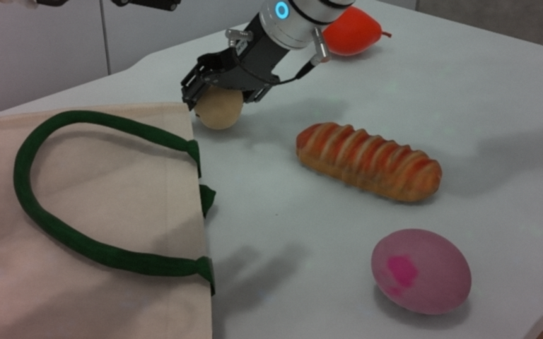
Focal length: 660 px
closest to cam between the surface at (97, 288) and the surface at (124, 15)? -> surface at (97, 288)
closest to cam between the surface at (487, 99) and the surface at (264, 184)? -> surface at (264, 184)
closest to cam between the surface at (393, 284) and the orange striped bread @ (412, 171)? -> surface at (393, 284)
closest to cam between the surface at (360, 217) and the surface at (507, 143)? -> surface at (360, 217)
how far is it the surface at (393, 284) to the orange striped bread @ (412, 171)
Give it in centimeters. -> 16.1
